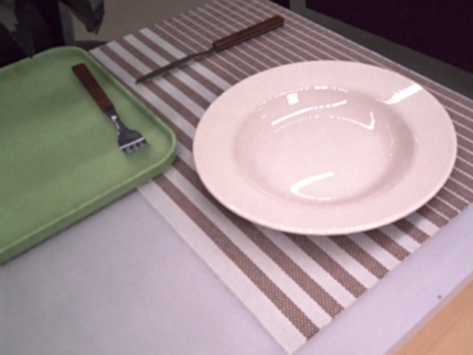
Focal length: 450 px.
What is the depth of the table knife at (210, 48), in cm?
54.6
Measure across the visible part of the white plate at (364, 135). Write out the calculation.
True span ≈ 21.0 cm
Edges: (192, 147), (456, 147)
Apparent span = 456 - 192 = 264 px
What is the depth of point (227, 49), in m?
0.536
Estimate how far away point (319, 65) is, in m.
0.440
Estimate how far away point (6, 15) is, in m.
0.362
